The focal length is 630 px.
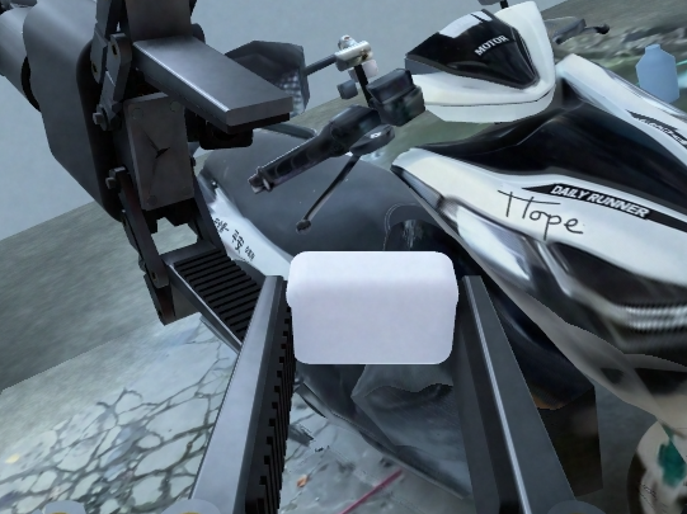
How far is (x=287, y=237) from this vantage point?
1175 mm

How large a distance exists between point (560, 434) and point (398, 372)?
0.257 meters

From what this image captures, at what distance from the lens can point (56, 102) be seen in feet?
0.949

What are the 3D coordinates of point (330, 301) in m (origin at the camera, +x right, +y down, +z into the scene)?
(-0.003, 0.010, 0.146)

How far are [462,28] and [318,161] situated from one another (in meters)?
0.229

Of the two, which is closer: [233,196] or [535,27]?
[535,27]

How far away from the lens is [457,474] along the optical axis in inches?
42.96

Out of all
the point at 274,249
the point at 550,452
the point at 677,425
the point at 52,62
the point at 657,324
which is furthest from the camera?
the point at 274,249

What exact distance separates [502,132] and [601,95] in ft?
0.491

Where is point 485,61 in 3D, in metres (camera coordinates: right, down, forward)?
(0.160, -0.220, 0.699)

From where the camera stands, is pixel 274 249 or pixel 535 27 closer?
pixel 535 27

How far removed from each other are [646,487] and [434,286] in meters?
0.872

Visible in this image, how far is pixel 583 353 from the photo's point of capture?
0.679 meters

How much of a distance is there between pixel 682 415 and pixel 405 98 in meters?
0.446

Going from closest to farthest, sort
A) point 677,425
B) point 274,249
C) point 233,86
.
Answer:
point 233,86 → point 677,425 → point 274,249

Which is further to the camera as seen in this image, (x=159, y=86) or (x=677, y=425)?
(x=677, y=425)

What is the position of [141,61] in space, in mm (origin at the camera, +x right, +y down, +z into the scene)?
(-68, -66, 210)

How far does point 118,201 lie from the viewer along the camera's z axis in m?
0.283

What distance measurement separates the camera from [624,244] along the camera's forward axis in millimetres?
593

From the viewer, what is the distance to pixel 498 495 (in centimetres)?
10.6

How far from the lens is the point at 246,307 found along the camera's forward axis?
0.231 metres

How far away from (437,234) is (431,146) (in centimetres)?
10.6

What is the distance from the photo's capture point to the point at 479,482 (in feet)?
0.400
